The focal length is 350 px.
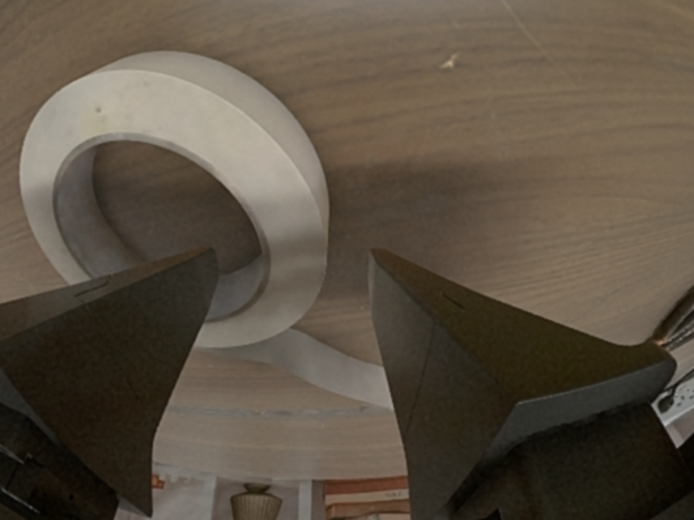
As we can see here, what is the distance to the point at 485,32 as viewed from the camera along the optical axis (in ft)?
0.261

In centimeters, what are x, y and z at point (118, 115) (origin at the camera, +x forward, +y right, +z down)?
(7.1, -5.9, -3.6)

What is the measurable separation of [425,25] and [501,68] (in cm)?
2.7

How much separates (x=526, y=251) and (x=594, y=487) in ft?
0.414

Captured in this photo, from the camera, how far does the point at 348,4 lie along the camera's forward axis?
0.248 feet

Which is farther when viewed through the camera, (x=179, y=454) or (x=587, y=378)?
(x=179, y=454)

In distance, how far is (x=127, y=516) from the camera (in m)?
0.392

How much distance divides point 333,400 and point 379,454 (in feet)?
0.514

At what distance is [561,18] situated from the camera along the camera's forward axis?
74mm

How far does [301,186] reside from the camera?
88 millimetres

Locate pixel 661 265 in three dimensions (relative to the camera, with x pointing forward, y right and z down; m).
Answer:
(0.152, 0.189, 0.010)

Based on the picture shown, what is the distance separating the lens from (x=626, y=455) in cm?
2.8

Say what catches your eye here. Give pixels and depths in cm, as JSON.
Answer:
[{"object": "masking tape", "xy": [181, 92], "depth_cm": 6.9}, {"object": "scissors", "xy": [682, 316], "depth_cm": 17.4}]

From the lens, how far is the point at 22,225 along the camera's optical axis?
0.411 feet

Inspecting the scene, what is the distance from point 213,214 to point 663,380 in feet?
0.438

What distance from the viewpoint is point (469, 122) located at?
0.327ft

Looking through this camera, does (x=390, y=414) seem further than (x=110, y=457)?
Yes

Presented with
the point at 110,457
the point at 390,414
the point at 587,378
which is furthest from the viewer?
the point at 390,414
